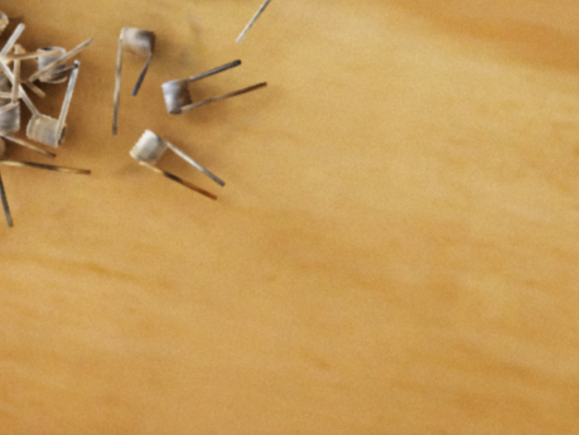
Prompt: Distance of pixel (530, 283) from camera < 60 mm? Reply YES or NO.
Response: NO.

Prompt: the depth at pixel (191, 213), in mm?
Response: 127 mm.

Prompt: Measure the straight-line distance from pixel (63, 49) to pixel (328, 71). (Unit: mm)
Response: 40 mm.

